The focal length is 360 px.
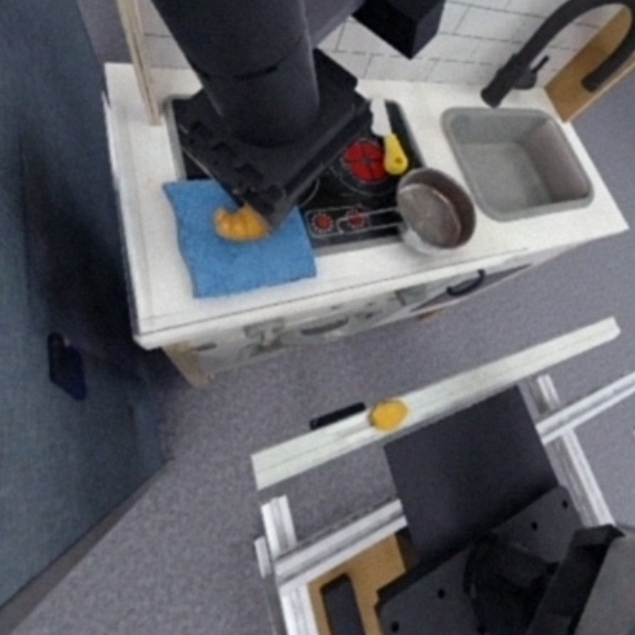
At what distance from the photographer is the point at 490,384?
1.172ft

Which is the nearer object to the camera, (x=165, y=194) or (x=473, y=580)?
(x=473, y=580)

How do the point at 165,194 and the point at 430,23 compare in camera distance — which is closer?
the point at 430,23

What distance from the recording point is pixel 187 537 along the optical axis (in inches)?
33.60

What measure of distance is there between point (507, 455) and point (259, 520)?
0.687 meters

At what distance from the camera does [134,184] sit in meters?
0.328

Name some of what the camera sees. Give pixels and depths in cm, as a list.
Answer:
- metal pan [424, 202]: 38.9 cm
- knife [396, 153]: 37.7 cm

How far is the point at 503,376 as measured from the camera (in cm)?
36.2

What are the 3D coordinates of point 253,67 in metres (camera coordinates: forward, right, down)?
(0.136, -0.024, -0.103)

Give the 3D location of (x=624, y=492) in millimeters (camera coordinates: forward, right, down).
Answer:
(1104, 993, 543)

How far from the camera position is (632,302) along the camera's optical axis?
1.317 metres

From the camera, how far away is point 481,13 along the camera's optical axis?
354 millimetres

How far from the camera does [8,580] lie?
259 mm

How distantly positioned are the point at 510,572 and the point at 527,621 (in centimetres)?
2.7

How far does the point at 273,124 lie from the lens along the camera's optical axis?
6.83 inches

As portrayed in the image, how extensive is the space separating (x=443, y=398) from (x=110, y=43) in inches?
54.03

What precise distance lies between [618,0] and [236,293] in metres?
0.528

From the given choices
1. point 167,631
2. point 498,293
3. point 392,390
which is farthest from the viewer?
point 498,293
